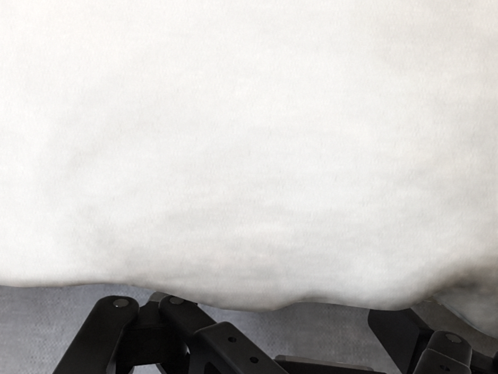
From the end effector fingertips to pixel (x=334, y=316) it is 4.1 centimeters.
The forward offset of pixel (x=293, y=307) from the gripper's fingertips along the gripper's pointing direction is 0.7 centimeters.
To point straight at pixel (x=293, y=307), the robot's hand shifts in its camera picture down.
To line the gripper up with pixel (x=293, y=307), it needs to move 0.7 centimeters to the right.
